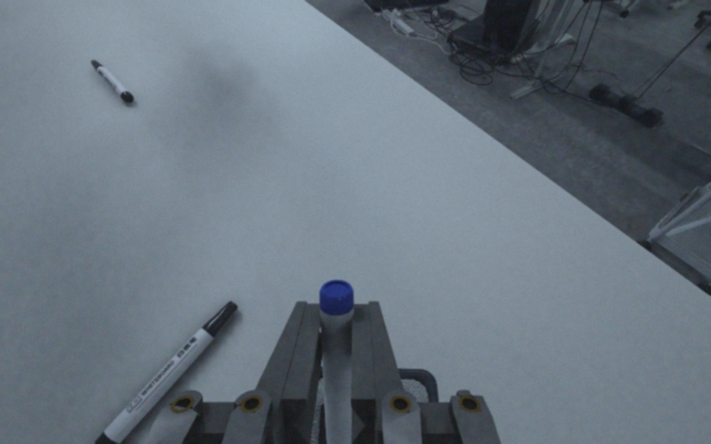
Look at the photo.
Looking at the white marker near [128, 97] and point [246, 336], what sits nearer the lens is point [246, 336].
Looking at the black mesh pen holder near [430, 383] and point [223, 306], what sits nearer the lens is the black mesh pen holder near [430, 383].
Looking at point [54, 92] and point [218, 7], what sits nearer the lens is point [54, 92].
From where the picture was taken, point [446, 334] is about 30.8 cm away.
